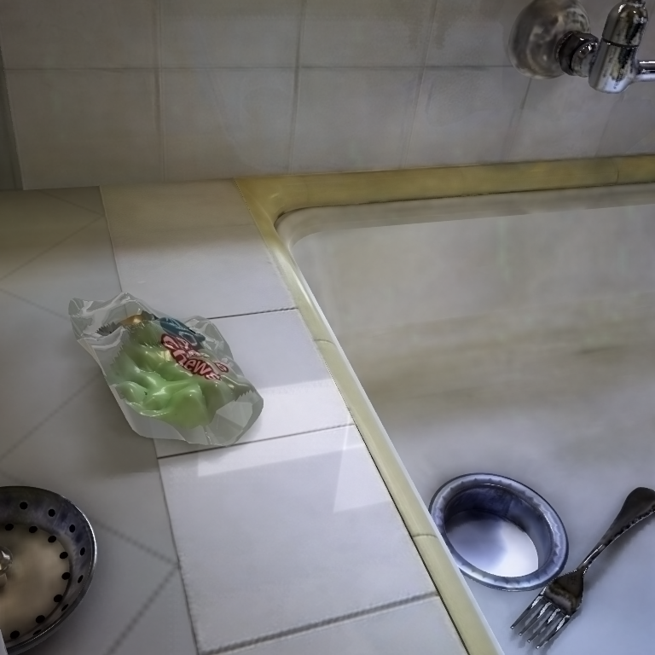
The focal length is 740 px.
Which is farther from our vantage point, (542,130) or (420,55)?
(542,130)

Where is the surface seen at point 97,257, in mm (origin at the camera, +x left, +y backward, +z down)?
(159, -515, -48)

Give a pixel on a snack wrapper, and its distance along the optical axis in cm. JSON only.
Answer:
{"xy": [152, 385], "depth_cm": 38.6}

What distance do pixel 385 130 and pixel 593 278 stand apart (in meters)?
0.279

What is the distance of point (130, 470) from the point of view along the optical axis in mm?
375

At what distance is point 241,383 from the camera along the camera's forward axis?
39.8 cm

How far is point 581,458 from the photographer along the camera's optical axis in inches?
26.13

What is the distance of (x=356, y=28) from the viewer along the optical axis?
1.909 feet

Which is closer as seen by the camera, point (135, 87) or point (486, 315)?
point (135, 87)

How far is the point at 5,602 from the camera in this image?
0.974 ft

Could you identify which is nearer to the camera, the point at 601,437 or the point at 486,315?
the point at 601,437

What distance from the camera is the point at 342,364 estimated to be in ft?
1.509

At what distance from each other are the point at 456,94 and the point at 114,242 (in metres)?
0.322

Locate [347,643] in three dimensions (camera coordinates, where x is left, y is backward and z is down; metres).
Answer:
(-0.008, -0.315, 0.134)

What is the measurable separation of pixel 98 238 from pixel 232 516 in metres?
0.263

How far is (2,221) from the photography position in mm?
538

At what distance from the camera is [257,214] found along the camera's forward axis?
0.585 metres

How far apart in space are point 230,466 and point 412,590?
4.34 inches
